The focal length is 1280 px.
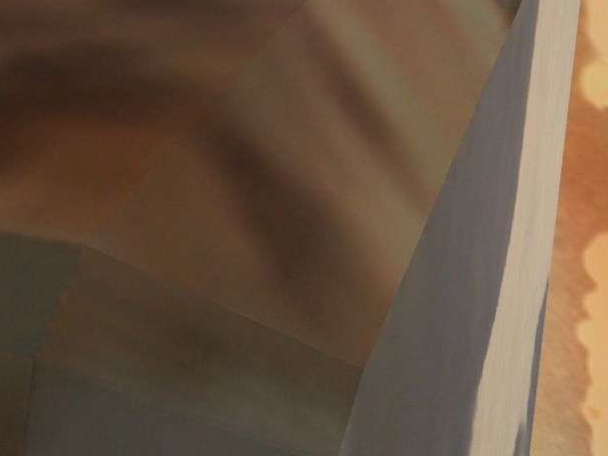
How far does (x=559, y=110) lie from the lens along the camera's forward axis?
0.093 metres

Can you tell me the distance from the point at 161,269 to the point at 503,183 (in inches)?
1.21

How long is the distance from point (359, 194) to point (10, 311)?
1.0 centimetres

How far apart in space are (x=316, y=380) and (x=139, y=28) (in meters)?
0.011

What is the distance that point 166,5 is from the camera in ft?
0.104

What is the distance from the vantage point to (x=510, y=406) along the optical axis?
0.077 metres

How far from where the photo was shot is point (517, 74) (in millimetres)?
50

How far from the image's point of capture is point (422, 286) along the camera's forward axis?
30mm

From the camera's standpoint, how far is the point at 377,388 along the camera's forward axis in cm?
2.5

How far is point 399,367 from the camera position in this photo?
0.028 metres

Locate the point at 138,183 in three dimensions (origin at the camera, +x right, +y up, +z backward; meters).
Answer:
(-0.003, 0.001, -0.022)

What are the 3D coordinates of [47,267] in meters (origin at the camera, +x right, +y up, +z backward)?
(-0.004, -0.001, -0.020)

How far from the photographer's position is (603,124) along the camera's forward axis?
0.252m

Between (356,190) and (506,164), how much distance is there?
0.024 meters

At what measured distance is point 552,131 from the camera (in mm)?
87

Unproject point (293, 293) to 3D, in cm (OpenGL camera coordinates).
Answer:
(0.0, -0.1, -2.4)
